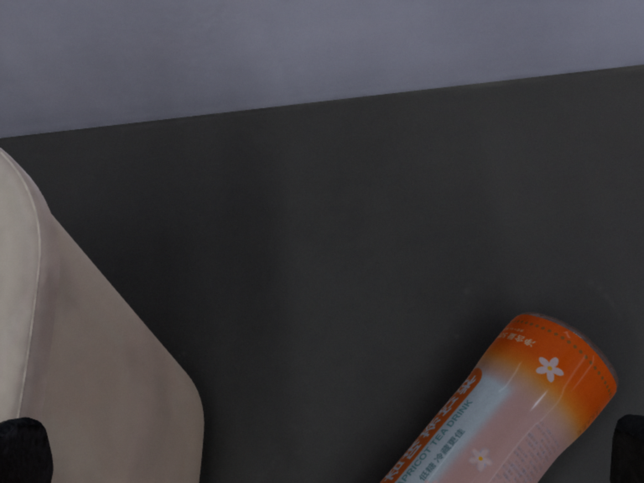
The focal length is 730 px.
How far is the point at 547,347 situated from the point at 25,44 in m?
0.341

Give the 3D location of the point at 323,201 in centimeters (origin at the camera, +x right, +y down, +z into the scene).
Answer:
(0.1, -2.6, 48.3)

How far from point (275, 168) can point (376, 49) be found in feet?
0.338

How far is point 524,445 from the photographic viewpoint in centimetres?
36.0

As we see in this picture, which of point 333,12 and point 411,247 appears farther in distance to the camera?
point 411,247

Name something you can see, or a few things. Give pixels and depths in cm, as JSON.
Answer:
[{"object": "plastic bottle", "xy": [492, 438], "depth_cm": 36.0}]

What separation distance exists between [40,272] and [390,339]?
0.943 ft

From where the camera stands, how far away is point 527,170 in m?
0.482

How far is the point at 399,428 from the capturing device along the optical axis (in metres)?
0.427

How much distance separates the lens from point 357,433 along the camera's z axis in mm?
427

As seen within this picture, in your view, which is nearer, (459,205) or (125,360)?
(125,360)

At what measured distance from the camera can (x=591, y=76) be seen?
1.655 feet

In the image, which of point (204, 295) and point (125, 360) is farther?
point (204, 295)

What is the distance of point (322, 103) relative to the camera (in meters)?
0.511

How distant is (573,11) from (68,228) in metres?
0.351

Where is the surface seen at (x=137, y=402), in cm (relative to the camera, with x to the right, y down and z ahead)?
(-7.0, 6.1, 27.9)

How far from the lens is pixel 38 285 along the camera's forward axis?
7.33 inches

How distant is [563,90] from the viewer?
502mm
